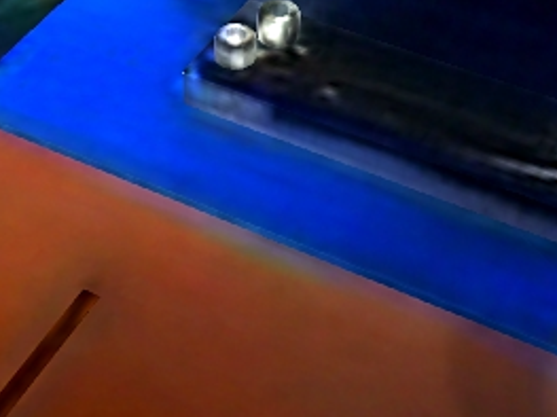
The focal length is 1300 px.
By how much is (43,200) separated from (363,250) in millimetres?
79

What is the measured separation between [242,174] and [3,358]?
0.078 m

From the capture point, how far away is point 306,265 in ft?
1.002

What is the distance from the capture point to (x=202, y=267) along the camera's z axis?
0.996 ft

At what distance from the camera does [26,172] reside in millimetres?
324

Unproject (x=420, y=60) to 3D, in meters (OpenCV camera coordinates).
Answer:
(0.036, -0.038, 0.340)

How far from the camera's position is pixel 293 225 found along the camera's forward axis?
311mm

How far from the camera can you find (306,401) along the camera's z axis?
0.277 metres

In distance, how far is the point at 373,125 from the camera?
1.054 feet

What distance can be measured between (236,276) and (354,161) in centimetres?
4.6

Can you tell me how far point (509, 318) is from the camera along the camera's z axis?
0.293m

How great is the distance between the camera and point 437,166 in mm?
313

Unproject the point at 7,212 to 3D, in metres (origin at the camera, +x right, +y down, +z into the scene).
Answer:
(-0.066, 0.001, 0.314)

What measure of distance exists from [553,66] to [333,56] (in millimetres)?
55

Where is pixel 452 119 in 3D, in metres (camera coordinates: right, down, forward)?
(0.042, -0.022, 0.324)

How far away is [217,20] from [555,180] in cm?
11.0

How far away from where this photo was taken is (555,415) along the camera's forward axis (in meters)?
0.278

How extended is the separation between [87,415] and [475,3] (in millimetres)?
139
